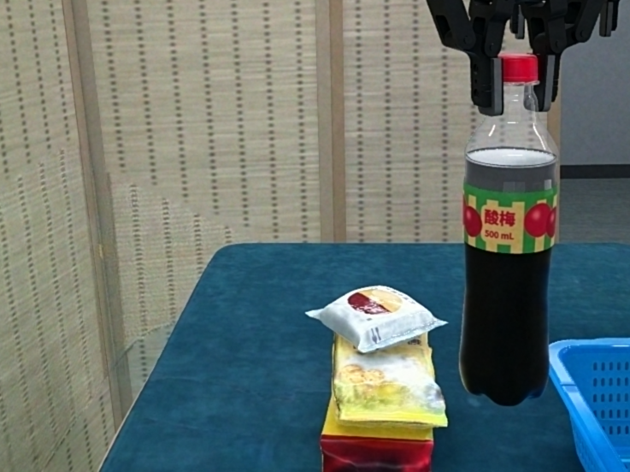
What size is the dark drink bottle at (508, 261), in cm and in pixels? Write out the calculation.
True span ≈ 22.0 cm
Edges: (505, 406), (512, 82)
Span in the image = √((512 - 505)² + (406 - 82)²) = 324 px
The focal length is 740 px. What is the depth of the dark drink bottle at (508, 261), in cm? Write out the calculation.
Depth = focal length × true span / span in the image = 740 × 22.0 / 324 = 50.2 cm
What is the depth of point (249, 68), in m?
1.465
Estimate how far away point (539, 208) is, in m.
0.480
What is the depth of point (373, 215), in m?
1.537
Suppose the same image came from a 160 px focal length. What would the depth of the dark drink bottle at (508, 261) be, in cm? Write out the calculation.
Depth = focal length × true span / span in the image = 160 × 22.0 / 324 = 10.9 cm
